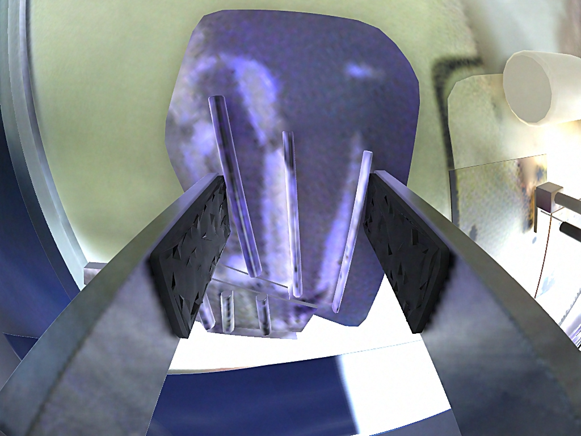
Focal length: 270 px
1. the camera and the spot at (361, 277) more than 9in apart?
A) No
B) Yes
A
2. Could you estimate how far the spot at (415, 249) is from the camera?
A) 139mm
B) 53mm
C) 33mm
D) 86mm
B
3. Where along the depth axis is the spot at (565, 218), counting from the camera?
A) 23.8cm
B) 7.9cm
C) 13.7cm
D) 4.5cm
C
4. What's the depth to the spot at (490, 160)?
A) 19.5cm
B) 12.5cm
B
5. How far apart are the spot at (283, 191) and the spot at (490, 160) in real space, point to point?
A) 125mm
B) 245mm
A
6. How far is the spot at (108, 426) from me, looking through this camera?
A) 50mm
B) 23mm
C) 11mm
B
